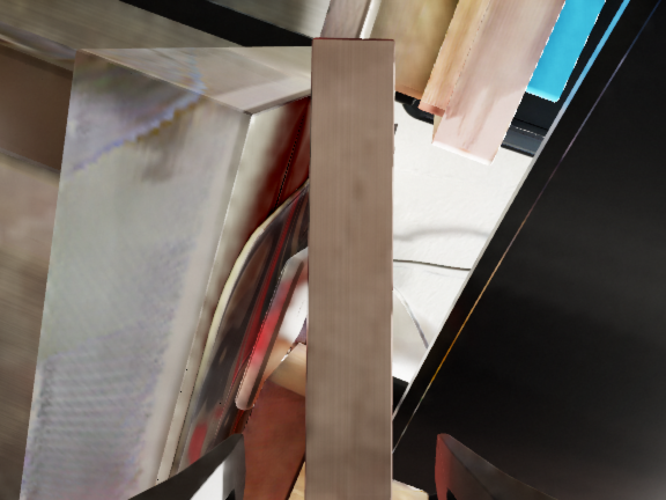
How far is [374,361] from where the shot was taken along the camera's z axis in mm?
139

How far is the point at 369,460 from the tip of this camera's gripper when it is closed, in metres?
0.012

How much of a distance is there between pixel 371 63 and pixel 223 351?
4.13 inches

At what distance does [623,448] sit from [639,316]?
13.8 cm

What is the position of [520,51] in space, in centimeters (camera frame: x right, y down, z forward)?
(6.5, -6.9, 18.8)

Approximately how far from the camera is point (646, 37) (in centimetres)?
31.0

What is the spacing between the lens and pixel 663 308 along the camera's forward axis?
1.307 feet

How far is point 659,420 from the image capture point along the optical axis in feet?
1.468

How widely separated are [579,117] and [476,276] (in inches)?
5.42

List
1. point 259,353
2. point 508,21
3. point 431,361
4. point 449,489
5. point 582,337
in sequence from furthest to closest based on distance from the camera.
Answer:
point 431,361 > point 582,337 > point 259,353 > point 508,21 > point 449,489

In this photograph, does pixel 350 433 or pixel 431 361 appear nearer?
pixel 350 433

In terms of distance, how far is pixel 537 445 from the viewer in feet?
1.601

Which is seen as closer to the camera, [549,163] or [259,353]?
[259,353]

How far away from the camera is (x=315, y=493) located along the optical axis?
0.451 feet

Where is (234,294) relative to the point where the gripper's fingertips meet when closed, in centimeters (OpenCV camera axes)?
(-3.2, -4.1, 2.0)

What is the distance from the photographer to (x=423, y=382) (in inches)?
19.07

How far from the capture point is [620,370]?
434 millimetres

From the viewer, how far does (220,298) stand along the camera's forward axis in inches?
6.32

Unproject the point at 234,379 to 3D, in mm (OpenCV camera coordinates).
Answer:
(-42, 55, 233)

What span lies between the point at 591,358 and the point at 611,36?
0.806 feet

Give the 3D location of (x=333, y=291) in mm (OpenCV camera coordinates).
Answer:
(0, 11, 140)

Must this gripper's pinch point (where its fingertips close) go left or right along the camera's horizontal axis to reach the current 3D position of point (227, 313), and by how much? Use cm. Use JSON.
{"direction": "left", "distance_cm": 3.4}

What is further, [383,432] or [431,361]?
[431,361]

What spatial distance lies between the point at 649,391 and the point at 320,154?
0.415m

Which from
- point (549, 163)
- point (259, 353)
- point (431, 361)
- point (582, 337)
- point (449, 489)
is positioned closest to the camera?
point (449, 489)

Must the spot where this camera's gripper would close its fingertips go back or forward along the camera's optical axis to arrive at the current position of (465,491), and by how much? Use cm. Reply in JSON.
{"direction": "back", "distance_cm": 3.1}

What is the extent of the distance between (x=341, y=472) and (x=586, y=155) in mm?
296
